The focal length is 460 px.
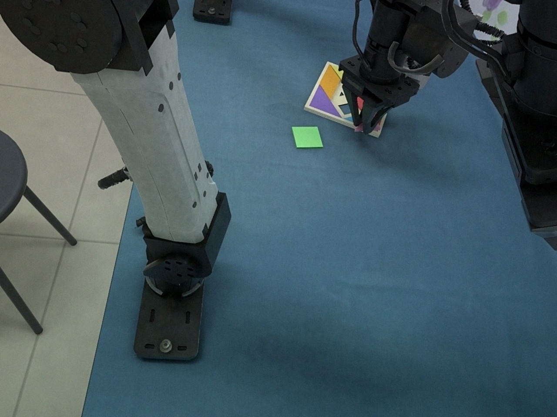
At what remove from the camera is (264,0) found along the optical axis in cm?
93.5

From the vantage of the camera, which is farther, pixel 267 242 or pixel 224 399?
pixel 267 242

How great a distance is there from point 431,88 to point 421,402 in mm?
569

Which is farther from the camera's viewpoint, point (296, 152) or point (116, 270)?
point (296, 152)

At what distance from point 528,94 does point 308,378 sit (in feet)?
1.304

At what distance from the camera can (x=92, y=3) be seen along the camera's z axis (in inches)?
8.86

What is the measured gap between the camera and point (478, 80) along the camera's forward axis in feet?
2.975

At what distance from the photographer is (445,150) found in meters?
0.782

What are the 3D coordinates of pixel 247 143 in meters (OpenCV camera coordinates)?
(-0.048, -0.100, 0.716)

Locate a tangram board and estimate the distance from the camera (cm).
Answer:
[339, 102], 79.9 cm

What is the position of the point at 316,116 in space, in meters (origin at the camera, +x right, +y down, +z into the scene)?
(0.063, -0.153, 0.775)

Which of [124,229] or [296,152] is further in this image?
[296,152]

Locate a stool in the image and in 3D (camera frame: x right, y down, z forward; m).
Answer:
(18, 174), at (-0.527, -0.069, 0.940)

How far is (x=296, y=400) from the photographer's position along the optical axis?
1.702 feet

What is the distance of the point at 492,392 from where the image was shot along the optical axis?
56.2cm

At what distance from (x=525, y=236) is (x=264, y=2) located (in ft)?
2.128

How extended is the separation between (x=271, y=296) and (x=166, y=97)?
0.333 m

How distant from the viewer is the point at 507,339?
1.984ft

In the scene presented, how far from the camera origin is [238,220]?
0.637 metres
